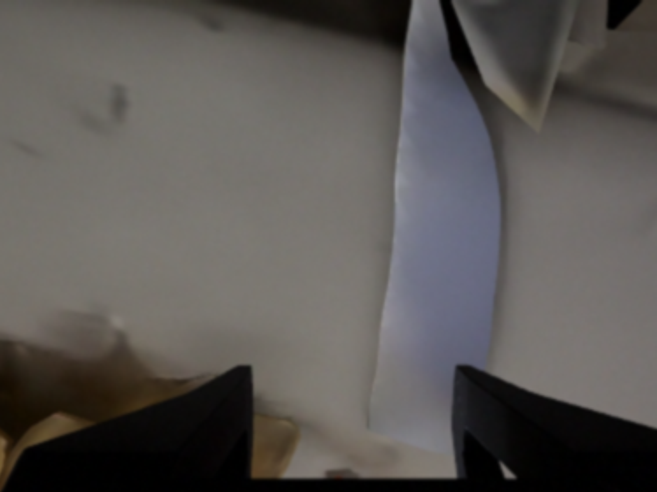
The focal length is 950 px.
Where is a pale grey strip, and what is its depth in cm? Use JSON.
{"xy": [424, 285], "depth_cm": 22.1}
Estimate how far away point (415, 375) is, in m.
0.244
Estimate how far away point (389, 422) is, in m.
0.260
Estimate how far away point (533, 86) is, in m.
0.180
